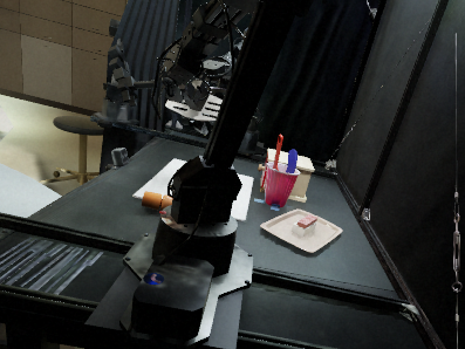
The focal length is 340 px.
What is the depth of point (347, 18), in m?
1.369
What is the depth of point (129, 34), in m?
1.305
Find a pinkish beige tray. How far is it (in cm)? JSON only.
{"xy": [281, 228], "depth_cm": 86.2}
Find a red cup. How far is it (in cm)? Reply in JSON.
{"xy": [278, 191], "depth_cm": 95.9}
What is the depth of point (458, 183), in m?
0.632
